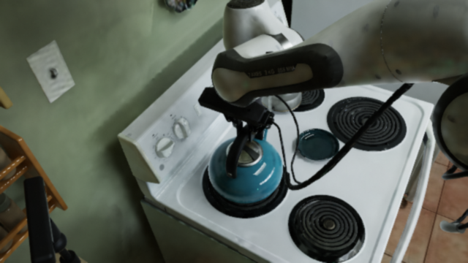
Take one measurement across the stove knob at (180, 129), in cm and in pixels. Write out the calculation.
Actual size ≈ 5.2 cm
Endpoints: (177, 119), (184, 138)
Size in the image = sqrt((184 - 177)^2 + (138 - 119)^2) = 20 px
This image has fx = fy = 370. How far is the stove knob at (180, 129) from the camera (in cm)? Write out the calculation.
Distance = focal length * actual size / size in the image = 370 * 5.2 / 20 = 96.2 cm
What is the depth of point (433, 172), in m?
2.117
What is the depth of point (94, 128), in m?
0.897
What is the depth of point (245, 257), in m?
0.939
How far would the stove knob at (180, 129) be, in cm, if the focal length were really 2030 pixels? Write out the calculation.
Distance = focal length * actual size / size in the image = 2030 * 5.2 / 20 = 527.8 cm
